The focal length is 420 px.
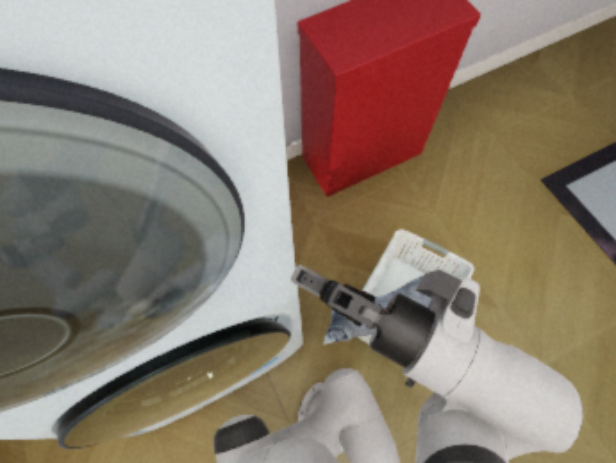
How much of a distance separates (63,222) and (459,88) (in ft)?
6.085

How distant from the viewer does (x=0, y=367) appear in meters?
0.331

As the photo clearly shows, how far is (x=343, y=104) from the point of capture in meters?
1.175

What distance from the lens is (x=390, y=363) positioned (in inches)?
52.42

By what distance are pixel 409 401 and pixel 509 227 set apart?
721mm

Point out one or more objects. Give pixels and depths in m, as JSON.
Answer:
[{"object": "white plastic basket", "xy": [404, 235], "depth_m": 1.308}]

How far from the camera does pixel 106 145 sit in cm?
23.2

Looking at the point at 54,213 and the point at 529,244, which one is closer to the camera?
the point at 54,213

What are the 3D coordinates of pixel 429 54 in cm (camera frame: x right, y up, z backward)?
(32.4, 47.3, -118.0)

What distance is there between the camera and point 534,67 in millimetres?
1873

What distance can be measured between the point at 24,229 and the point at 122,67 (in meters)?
0.111

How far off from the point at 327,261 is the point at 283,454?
95.1 cm

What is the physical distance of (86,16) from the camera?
0.649 ft

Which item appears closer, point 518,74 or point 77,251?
point 77,251

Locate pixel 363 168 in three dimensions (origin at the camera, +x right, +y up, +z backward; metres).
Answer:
(0.197, 0.222, -1.548)

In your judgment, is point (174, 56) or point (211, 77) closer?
point (174, 56)

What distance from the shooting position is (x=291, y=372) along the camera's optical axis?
4.319 feet

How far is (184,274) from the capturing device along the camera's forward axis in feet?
1.271
